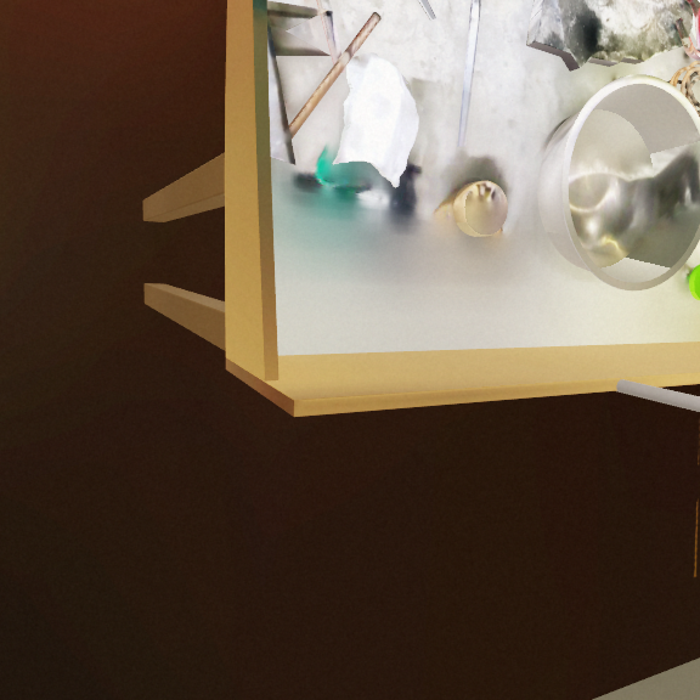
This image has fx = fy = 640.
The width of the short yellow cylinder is 63 mm.
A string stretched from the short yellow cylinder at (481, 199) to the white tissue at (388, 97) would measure 147 mm.
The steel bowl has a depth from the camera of 818 mm.
